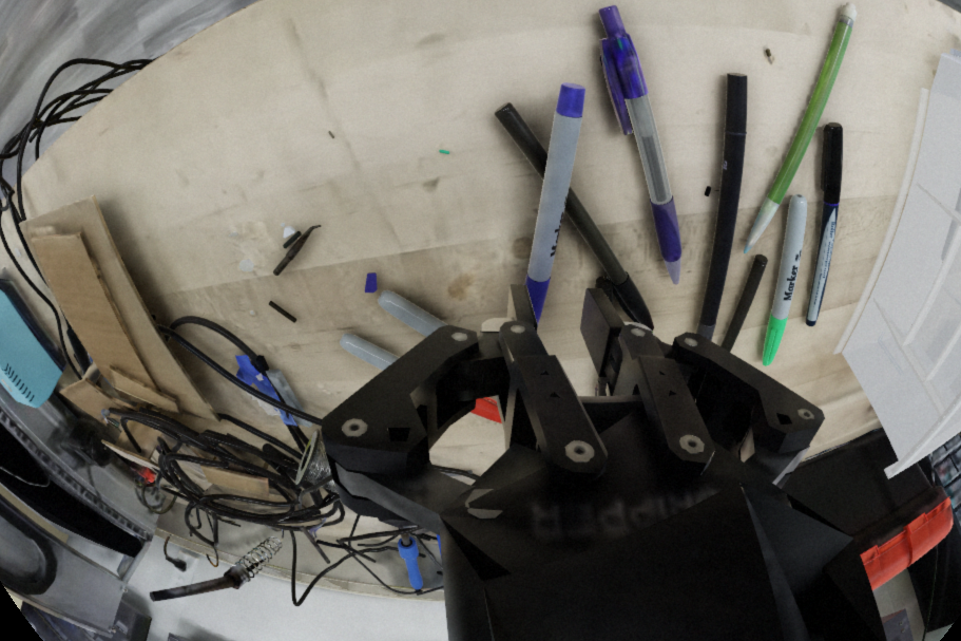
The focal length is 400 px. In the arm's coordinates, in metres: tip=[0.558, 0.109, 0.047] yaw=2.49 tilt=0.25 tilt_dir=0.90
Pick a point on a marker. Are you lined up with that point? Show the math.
Marker: at (552, 223)
Where the gripper would land: (548, 279)
Error right in the picture ~ -0.003 m
Error up in the picture ~ 0.033 m
Picture right, in the arm's axes = (cos(yaw), sin(yaw)) = (cos(2.49), sin(2.49)) = (-0.795, 0.606)
Picture up, in the arm's axes = (-sin(yaw), cos(yaw)) = (-0.606, -0.795)
Move = error right * picture right + error up * picture up = -0.003 * (-0.795, 0.606) + 0.033 * (-0.606, -0.795) = (-0.018, -0.028) m
New position = tip + move = (0.558, 0.109) + (-0.018, -0.028) = (0.540, 0.081) m
Length of the move = sqrt((-0.018)**2 + (-0.028)**2) = 0.033 m
Lined up (within 0.02 m)? 0.033 >= 0.02, so no
